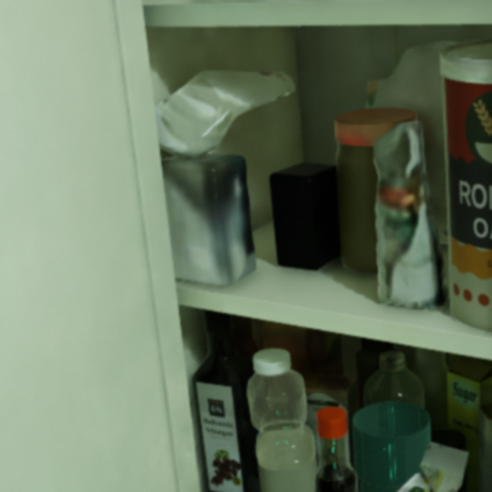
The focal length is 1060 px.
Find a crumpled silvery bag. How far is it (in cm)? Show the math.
Pixel: (408, 232)
Endpoints: (390, 130), (415, 306)
Apparent size = sqrt((415 - 390)**2 + (306 - 130)**2) = 178 px
Real size ~ 16.5 cm
Distance from the camera = focal length * real size / apparent size = 1060 * 16.5 / 178 = 98.3 cm
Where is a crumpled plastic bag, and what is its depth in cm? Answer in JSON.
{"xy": [180, 126], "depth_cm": 106.0}
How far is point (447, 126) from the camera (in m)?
0.908
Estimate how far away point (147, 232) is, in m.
1.017
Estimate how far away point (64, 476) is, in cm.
91.7
